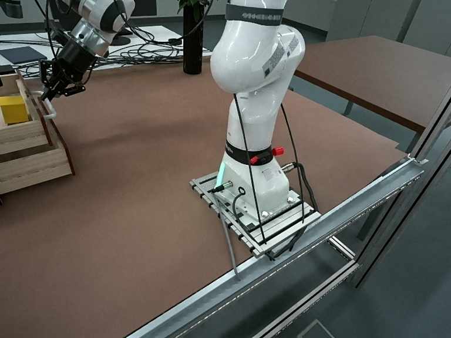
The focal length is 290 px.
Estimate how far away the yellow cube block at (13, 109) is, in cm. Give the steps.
Real span ≈ 6.6 cm
Opposite edges: (12, 96), (15, 122)
Apparent span = √((15 − 12)² + (122 − 96)²) = 26 px
Depth = focal length × real span / apparent span = 290 × 6.6 / 26 = 73.6 cm
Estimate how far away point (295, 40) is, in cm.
59.1
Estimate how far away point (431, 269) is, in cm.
157.7
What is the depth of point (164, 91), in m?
1.261
